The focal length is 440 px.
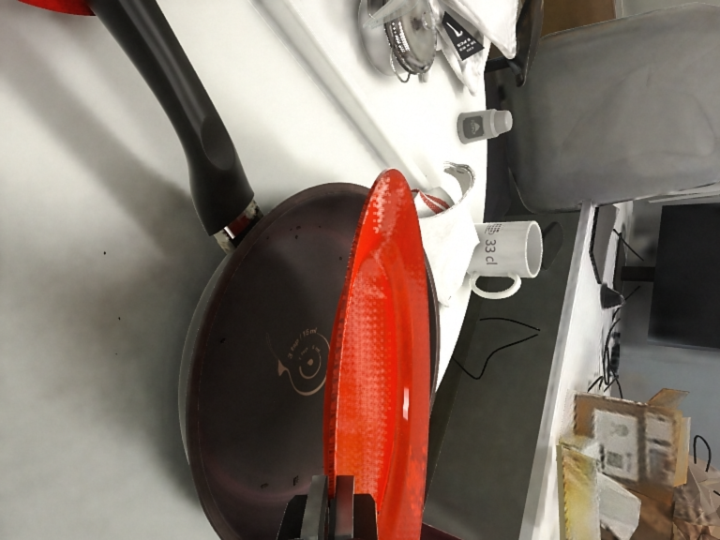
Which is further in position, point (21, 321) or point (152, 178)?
point (152, 178)

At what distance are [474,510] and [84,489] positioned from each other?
1.862 metres

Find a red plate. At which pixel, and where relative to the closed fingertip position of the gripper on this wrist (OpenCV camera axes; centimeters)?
(368,325), offset (1.4, -4.8, 10.2)

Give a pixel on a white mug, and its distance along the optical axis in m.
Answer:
[522,253], 0.618 m

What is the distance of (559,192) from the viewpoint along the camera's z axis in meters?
1.446

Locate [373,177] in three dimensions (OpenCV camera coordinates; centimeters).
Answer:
(1.5, -10.2, 49.0)

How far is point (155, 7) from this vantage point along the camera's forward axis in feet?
0.679

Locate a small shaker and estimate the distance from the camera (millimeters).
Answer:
(483, 125), 635 millimeters

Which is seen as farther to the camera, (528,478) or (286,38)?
(528,478)

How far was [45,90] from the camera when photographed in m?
0.245

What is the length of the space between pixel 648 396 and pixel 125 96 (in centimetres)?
200.9

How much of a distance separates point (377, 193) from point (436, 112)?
45.2 cm

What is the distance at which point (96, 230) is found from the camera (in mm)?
267

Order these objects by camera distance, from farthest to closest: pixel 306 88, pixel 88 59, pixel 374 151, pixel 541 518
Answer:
pixel 541 518 > pixel 374 151 > pixel 306 88 > pixel 88 59

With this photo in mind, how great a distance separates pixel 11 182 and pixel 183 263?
0.350ft

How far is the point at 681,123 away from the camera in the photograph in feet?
4.070

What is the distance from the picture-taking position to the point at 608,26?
1168mm

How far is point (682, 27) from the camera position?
44.10 inches

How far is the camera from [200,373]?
26.1cm

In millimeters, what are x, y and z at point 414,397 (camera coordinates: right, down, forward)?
(44, 102, 355)
